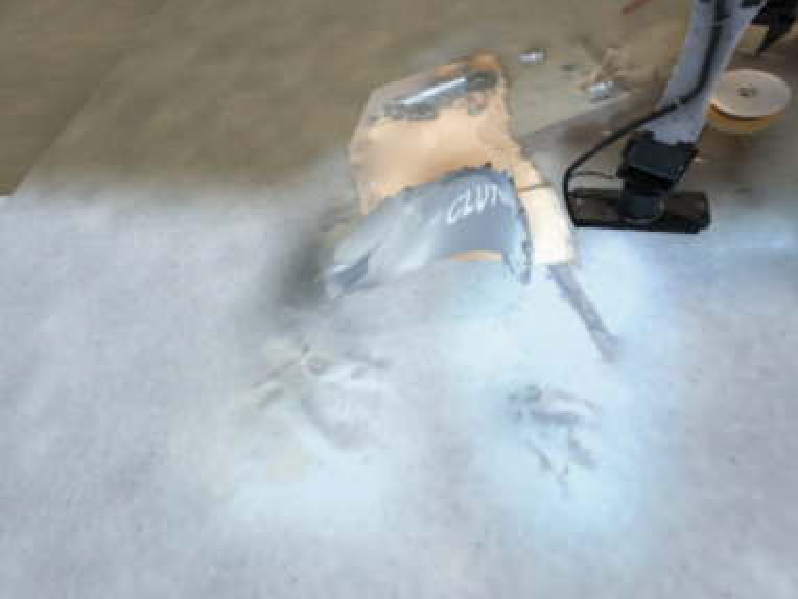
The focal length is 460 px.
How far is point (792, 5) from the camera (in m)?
0.668
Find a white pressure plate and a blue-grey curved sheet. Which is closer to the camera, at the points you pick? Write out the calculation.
White pressure plate: at (728, 82), depth: about 82.4 cm
Blue-grey curved sheet: at (406, 238), depth: about 74.8 cm
Depths: 74.8 < 82.4
Closer to the camera: blue-grey curved sheet
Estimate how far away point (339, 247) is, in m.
0.806
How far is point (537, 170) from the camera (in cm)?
86.8
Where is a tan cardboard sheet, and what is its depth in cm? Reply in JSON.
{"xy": [383, 168], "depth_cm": 96.3}
